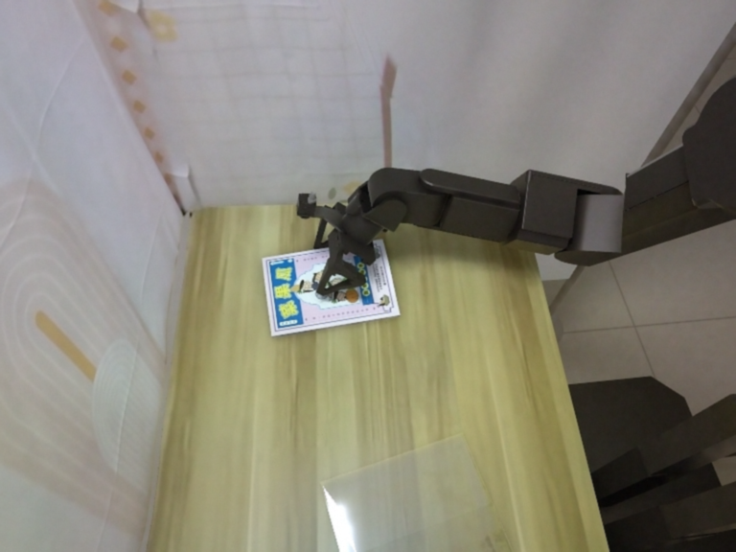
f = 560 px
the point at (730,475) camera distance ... 1.50m
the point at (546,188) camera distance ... 0.80m
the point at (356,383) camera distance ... 0.83m
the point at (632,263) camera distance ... 1.84m
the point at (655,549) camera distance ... 1.17m
